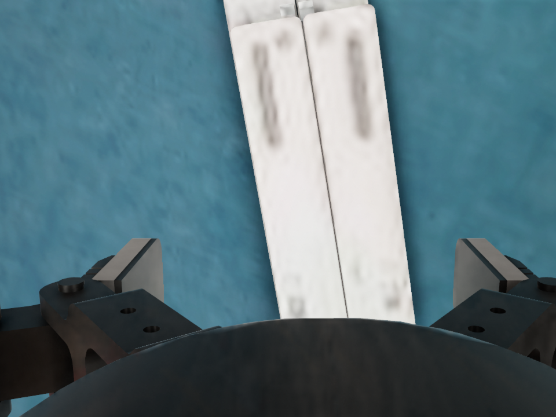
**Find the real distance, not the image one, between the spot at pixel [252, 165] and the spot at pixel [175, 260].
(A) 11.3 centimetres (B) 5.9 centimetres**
(B)

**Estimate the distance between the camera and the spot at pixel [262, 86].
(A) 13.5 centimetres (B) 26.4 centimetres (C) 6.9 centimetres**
(B)

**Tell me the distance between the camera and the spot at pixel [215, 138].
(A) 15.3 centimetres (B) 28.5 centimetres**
(B)

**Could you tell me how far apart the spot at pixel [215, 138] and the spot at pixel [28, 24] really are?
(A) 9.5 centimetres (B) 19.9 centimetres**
(A)

